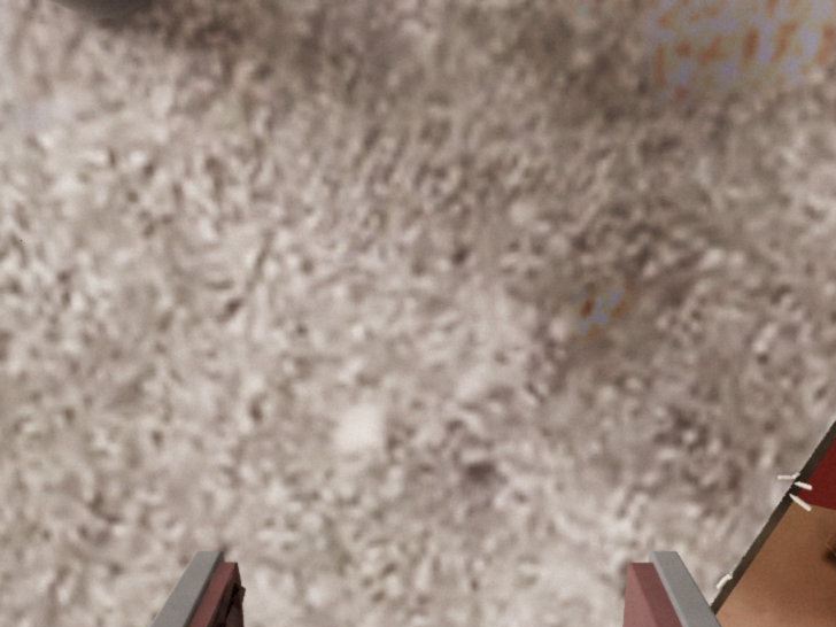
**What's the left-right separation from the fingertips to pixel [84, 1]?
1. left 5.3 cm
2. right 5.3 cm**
1

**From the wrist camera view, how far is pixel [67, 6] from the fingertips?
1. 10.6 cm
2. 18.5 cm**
1

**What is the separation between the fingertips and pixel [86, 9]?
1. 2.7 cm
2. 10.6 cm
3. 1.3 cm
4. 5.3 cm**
2

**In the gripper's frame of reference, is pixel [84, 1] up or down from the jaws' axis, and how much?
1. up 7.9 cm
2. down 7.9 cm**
1

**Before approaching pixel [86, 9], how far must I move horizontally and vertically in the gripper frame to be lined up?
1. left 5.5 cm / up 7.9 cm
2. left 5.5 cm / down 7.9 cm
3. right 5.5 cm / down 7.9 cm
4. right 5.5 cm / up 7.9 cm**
1

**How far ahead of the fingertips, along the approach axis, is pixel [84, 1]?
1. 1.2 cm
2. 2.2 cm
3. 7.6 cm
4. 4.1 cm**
4

